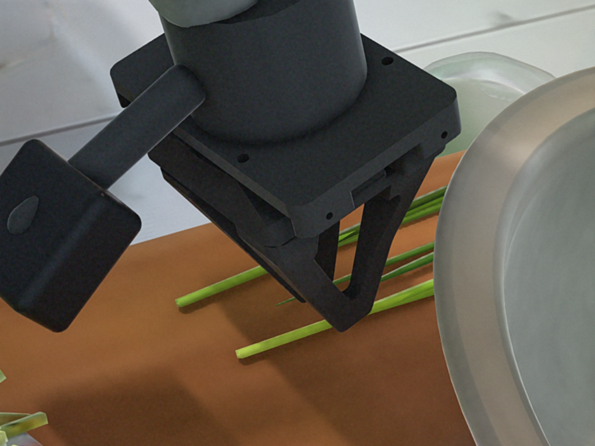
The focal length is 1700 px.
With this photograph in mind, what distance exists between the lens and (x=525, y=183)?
0.542 meters

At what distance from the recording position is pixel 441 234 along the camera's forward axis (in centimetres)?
50.5

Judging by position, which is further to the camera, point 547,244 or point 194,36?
point 547,244

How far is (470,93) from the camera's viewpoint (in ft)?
3.596

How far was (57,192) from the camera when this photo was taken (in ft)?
1.586

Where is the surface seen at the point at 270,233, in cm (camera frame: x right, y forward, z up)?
(-0.8, 50.9, -0.3)

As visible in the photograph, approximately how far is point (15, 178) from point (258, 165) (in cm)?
7.1

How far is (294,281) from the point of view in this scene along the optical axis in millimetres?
535

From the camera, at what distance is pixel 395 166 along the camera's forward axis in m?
0.526

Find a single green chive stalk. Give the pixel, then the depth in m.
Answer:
[325, 326], 0.601 m

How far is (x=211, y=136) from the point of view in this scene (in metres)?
0.514

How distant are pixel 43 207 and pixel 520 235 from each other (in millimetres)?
166

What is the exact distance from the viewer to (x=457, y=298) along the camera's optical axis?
485 mm

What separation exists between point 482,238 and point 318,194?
57 mm

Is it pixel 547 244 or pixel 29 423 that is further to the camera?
pixel 547 244

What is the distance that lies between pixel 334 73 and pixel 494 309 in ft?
0.273

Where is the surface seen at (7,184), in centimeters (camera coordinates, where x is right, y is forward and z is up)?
(-8.4, 49.6, 1.1)

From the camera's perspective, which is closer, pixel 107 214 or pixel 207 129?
pixel 107 214
